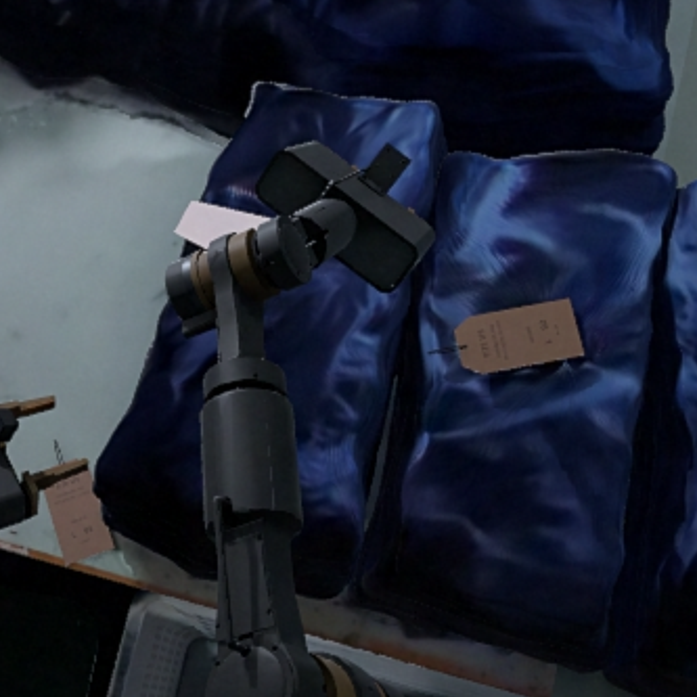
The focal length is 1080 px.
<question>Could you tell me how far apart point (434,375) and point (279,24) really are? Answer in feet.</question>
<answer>1.6 feet</answer>
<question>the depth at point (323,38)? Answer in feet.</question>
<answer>4.2 feet</answer>
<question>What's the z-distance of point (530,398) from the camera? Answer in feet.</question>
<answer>3.5 feet</answer>
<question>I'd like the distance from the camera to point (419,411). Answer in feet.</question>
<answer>3.6 feet</answer>
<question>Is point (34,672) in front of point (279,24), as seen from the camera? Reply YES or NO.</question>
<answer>NO</answer>
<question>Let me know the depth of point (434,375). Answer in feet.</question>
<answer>3.6 feet</answer>
